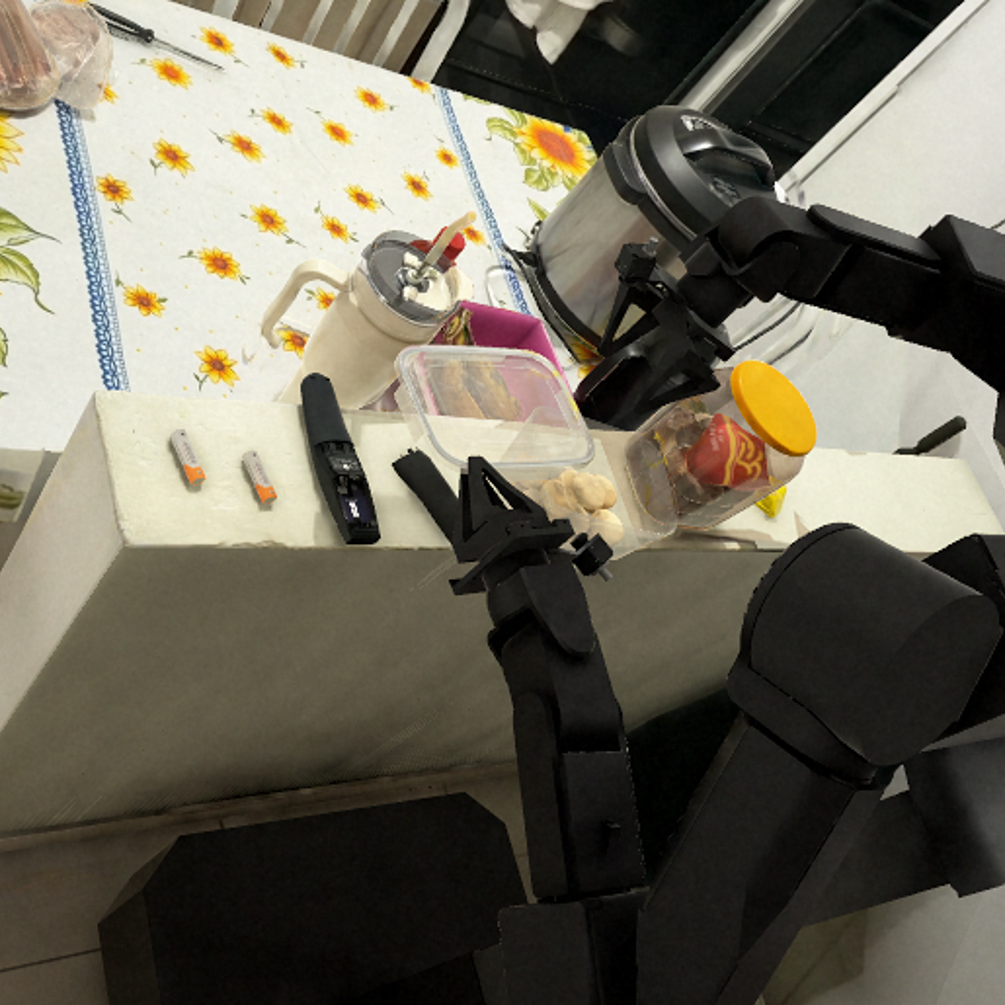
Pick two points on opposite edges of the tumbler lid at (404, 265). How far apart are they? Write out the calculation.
True size ≈ 10.5 cm
Opposite edges: (376, 237), (453, 314)
Apparent size = √((453 - 376)² + (314 - 237)²) = 109 px
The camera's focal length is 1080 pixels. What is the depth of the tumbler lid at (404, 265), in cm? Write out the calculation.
Distance from the camera = focal length · true size / apparent size = 1080 · 10.5 / 109 = 104.0 cm
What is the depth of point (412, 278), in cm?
106.1
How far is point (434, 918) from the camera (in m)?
1.624
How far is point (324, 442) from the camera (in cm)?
101.5
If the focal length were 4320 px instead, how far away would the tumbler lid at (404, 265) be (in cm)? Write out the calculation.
Distance from the camera = focal length · true size / apparent size = 4320 · 10.5 / 109 = 416.1 cm
